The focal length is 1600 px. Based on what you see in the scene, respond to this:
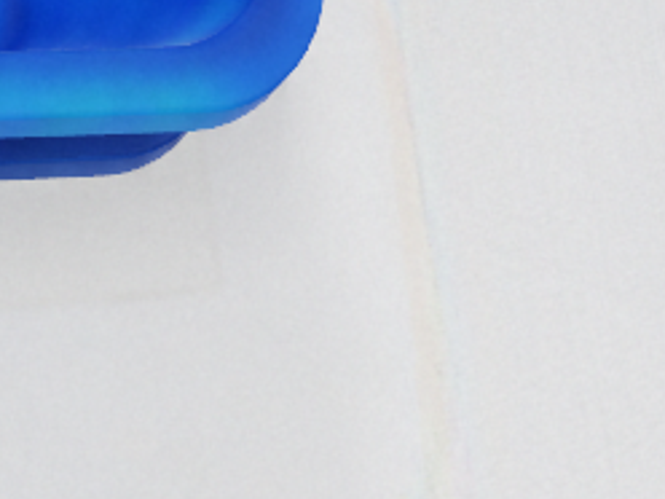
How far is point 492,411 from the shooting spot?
16.27 inches

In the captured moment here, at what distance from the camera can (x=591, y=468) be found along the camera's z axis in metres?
0.426

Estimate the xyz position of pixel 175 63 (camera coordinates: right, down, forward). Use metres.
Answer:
(-0.025, -0.030, 0.254)

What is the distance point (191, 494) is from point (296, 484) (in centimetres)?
2.7

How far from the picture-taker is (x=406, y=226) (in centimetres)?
40.9

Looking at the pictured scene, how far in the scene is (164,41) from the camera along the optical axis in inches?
10.71

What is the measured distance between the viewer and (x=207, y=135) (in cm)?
38.5

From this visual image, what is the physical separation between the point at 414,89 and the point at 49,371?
0.125 m

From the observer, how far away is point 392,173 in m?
0.410

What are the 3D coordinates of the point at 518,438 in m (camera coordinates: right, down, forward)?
(0.046, 0.047, 0.416)

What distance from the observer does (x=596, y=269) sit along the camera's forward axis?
437 mm

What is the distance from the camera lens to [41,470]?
35.1 centimetres

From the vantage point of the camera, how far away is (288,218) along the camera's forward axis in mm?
393

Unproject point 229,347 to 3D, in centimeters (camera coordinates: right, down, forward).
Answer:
(-2.4, 2.3, 37.9)
